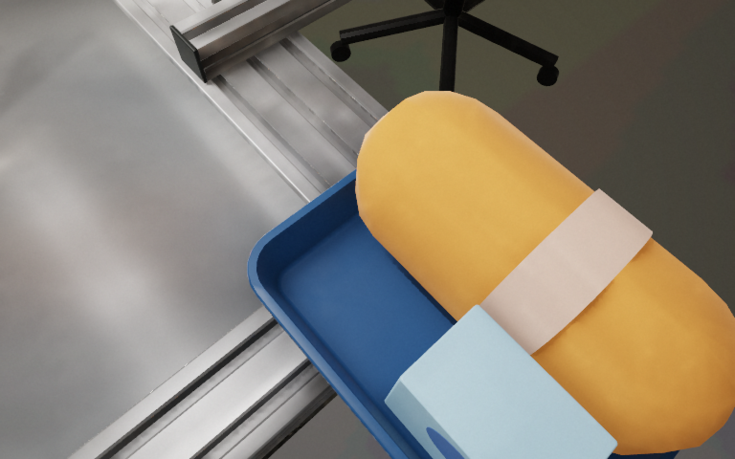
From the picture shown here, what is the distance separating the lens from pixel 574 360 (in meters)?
0.187

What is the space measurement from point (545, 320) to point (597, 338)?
0.063ft

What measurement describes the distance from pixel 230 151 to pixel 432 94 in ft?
0.512

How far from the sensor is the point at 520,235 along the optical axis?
0.643 ft

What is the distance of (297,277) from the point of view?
274mm

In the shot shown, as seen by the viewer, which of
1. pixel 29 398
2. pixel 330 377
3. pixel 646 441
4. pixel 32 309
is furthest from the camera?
pixel 32 309

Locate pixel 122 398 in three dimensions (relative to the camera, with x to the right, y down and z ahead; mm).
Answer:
(-128, 88, 254)

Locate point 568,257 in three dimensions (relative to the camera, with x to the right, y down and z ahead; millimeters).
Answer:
(78, 11, 187)

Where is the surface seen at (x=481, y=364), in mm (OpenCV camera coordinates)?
(45, 53, 190)

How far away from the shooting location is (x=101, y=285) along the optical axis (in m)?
0.280

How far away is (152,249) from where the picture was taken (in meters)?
0.292

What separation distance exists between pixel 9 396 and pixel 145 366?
0.068 metres

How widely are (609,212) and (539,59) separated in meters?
1.263

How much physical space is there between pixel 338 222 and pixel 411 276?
0.053 meters

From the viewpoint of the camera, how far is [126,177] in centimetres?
31.3

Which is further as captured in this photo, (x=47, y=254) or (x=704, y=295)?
(x=47, y=254)

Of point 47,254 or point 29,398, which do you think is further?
point 47,254

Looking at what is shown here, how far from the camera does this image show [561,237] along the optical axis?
0.191m

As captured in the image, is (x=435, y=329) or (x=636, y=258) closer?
(x=636, y=258)

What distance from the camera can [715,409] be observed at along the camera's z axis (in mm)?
174

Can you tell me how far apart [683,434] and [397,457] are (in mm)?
111

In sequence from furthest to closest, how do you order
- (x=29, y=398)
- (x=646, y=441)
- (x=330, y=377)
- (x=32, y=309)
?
(x=32, y=309)
(x=29, y=398)
(x=330, y=377)
(x=646, y=441)

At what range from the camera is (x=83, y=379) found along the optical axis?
25.7 centimetres
